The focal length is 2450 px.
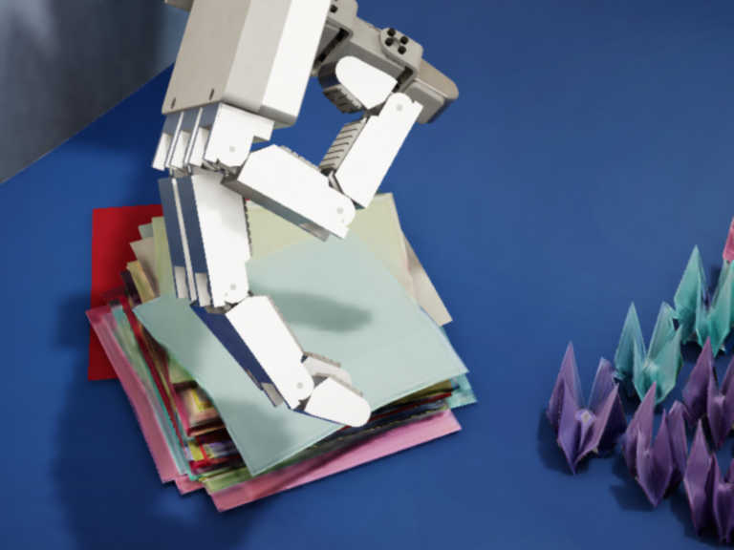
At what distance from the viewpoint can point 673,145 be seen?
152.1 cm

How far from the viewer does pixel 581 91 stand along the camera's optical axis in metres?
1.562

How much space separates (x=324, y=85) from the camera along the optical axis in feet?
3.431

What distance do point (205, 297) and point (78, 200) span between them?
0.463m

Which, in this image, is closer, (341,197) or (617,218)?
(341,197)

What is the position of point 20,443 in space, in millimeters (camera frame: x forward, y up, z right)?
(1361, -94, -193)

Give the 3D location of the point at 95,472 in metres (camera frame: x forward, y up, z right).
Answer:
(1.344, -0.108, -0.149)

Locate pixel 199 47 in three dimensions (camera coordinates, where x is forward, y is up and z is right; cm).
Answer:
(106.2, 9.9, -7.3)

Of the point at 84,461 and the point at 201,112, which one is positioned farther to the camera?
the point at 84,461

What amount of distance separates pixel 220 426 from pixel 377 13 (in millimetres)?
407

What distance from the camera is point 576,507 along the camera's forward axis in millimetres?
1313

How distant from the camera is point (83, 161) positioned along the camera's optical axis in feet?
5.022

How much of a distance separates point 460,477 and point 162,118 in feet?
1.173

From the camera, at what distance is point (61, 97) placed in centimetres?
165.1

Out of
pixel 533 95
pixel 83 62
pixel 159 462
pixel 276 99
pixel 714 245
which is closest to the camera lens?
pixel 276 99

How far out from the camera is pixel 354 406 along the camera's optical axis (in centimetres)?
106.0

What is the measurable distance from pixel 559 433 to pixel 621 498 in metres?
0.051

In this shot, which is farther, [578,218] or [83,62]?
[83,62]

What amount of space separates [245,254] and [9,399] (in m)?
0.384

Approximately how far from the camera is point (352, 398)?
1060 millimetres

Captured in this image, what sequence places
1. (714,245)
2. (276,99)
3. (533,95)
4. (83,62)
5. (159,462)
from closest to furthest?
(276,99) → (159,462) → (714,245) → (533,95) → (83,62)

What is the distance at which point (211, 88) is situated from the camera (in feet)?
3.352

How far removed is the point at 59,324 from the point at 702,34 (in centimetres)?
47.2
